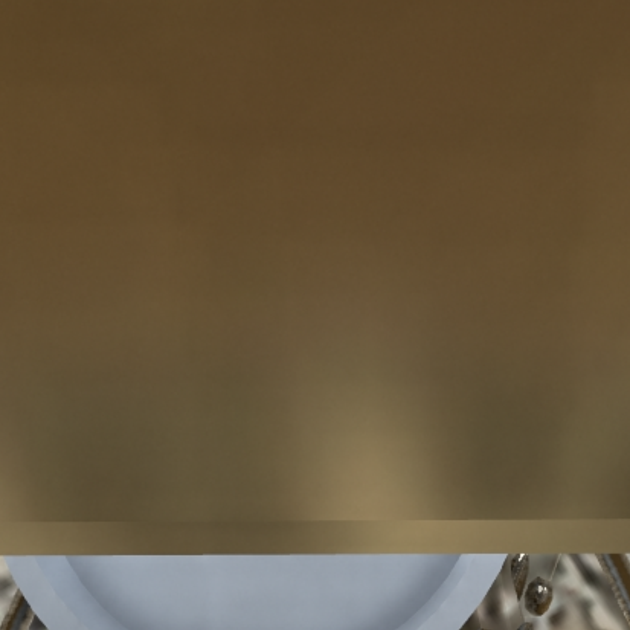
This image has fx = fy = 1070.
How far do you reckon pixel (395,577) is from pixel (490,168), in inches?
~3.8 inches.
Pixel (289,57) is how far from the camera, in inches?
~1.1 inches.
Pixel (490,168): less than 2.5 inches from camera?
Yes.
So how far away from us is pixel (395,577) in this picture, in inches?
~4.7 inches.
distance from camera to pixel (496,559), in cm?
~11.1 centimeters.
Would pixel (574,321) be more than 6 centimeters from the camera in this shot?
No.
